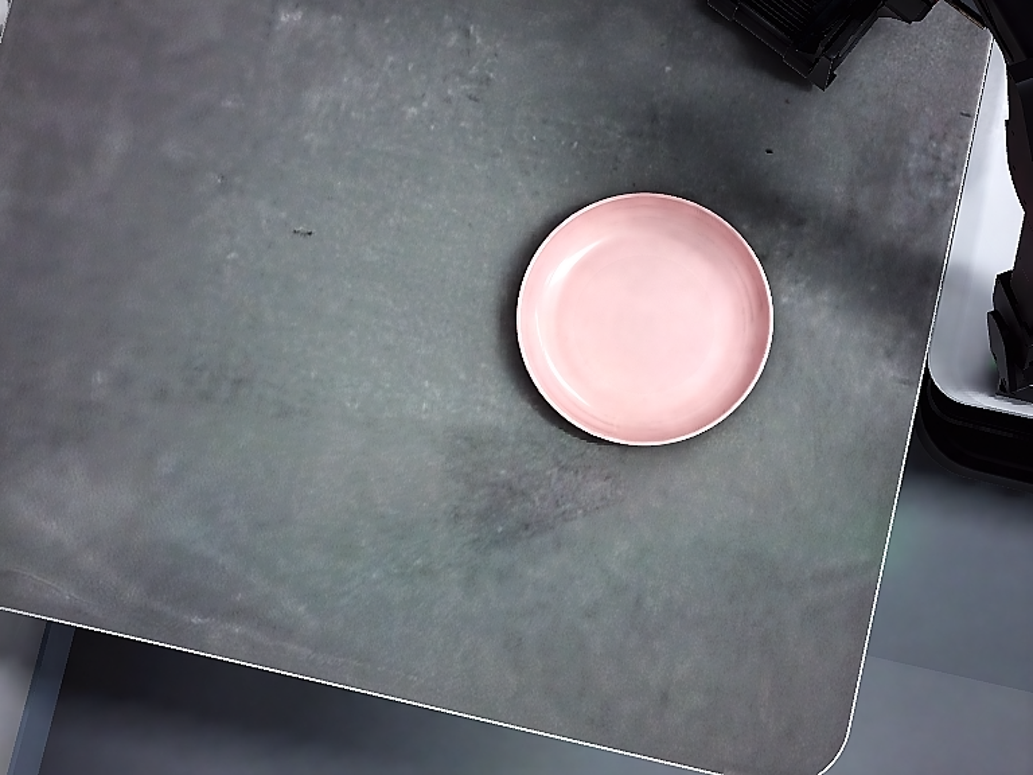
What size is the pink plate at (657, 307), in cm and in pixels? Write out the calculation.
Actual span ≈ 19.7 cm
Edge pixels: (554, 228), (734, 408)
Span in the image = √((734 - 554)² + (408 - 228)²) = 255 px
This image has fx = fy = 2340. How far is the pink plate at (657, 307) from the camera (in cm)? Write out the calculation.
Distance = focal length · actual span / span in the image = 2340 · 19.7 / 255 = 180.8 cm
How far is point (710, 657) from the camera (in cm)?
177.9
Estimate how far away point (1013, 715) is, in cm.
250.9
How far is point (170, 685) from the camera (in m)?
2.546
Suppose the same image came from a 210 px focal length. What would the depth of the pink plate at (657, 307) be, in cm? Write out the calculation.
Distance = focal length · actual span / span in the image = 210 · 19.7 / 255 = 16.2 cm
